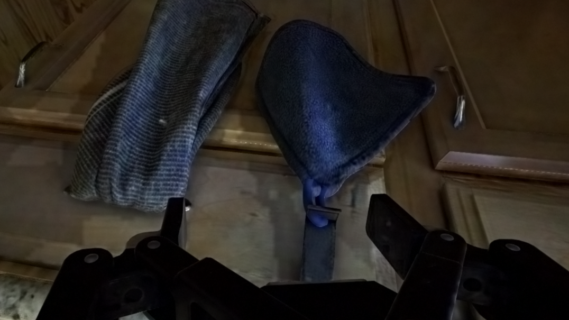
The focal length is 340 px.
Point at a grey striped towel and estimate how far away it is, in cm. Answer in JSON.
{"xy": [188, 17], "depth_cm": 41.6}
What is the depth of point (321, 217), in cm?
26.8
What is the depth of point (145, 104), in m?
0.327
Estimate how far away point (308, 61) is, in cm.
36.5
